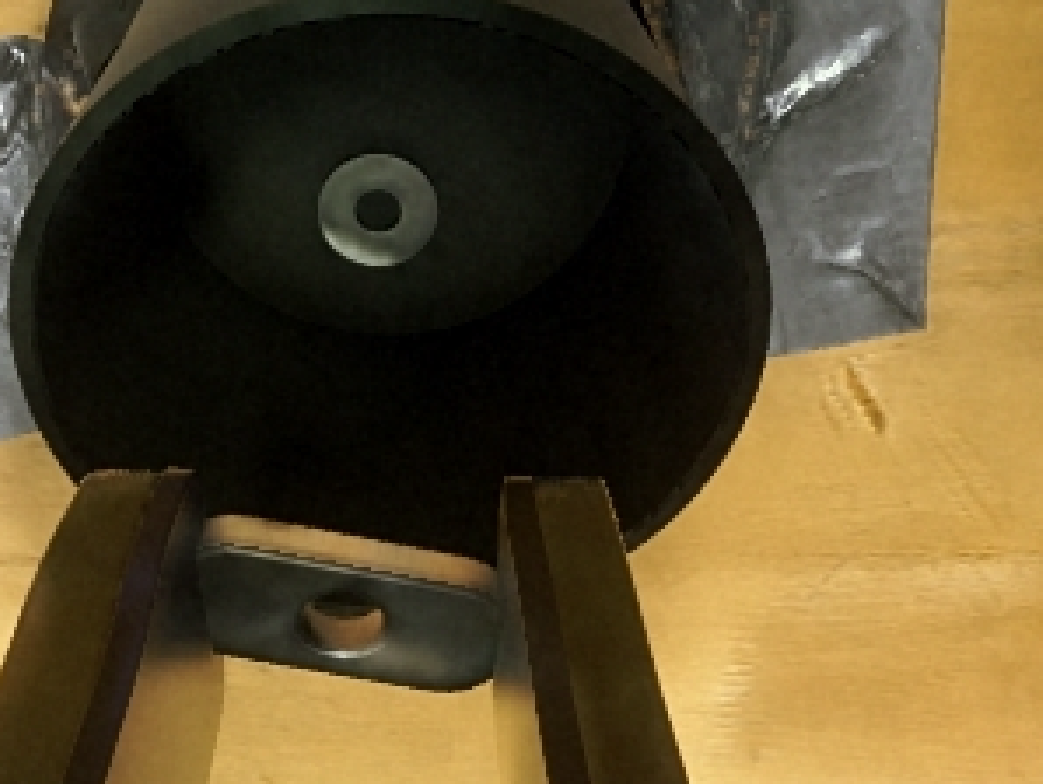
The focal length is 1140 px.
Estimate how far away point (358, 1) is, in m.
0.10
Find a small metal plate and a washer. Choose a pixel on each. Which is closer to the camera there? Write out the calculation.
Small metal plate: at (428, 617), depth: about 7.8 cm
Washer: at (404, 243), depth: about 18.0 cm
Depths: 7.8 < 18.0
Closer: small metal plate
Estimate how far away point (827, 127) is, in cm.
17.6
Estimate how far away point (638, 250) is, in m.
0.16
